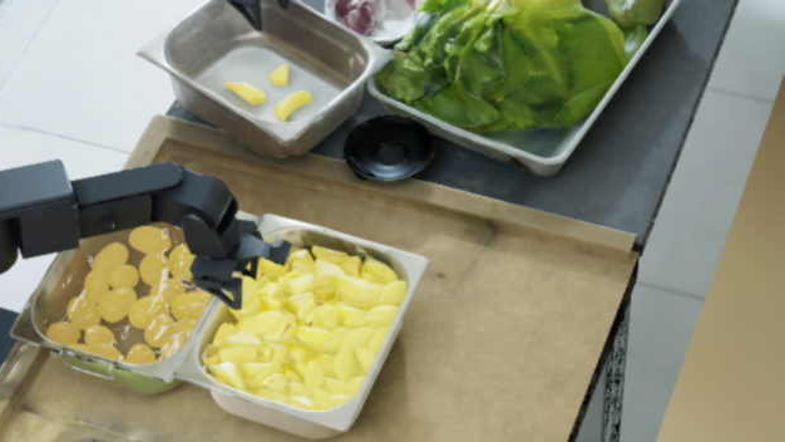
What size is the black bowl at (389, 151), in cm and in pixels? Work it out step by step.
Actual span ≈ 14.5 cm
Edges: (343, 148), (435, 148)
Span in the image = 435 − 343 = 92 px
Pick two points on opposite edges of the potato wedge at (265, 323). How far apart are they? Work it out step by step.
Actual span ≈ 6.0 cm
Edges: (243, 331), (282, 317)
Span in the image = √((282 − 243)² + (331 − 317)²) = 41 px
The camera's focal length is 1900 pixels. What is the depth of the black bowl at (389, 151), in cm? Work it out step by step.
Distance from the camera = focal length × actual span ÷ span in the image = 1900 × 14.5 ÷ 92 = 299.5 cm
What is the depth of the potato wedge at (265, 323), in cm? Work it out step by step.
Distance from the camera = focal length × actual span ÷ span in the image = 1900 × 6.0 ÷ 41 = 278.0 cm
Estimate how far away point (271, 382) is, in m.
2.676
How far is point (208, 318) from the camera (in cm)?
273.2
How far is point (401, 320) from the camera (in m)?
2.793
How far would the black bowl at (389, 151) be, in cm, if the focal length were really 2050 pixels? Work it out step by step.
Distance from the camera = focal length × actual span ÷ span in the image = 2050 × 14.5 ÷ 92 = 323.1 cm
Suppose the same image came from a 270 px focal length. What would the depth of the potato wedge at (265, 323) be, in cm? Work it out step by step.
Distance from the camera = focal length × actual span ÷ span in the image = 270 × 6.0 ÷ 41 = 39.5 cm
